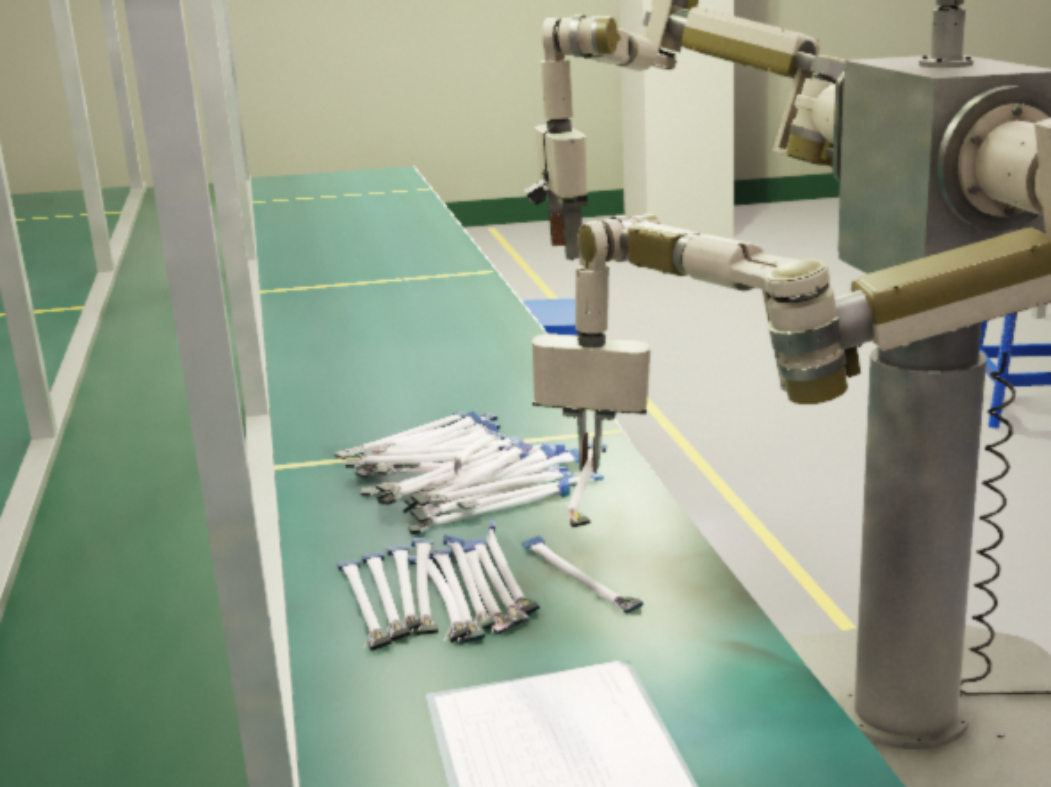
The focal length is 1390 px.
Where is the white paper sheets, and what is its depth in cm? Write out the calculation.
Position in the image: (608, 759)
Opposite edges: (447, 781), (671, 736)
Apparent size = sqrt((671 - 447)^2 + (781 - 736)^2) = 228 px
True size: about 22.6 cm
Distance = focal length * true size / apparent size = 1390 * 22.6 / 228 = 137.8 cm
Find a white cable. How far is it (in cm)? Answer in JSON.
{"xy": [522, 449], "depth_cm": 203.2}
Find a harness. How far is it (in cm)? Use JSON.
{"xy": [453, 517], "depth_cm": 190.5}
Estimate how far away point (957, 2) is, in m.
1.714
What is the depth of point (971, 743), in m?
2.053
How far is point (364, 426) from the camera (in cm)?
229.5
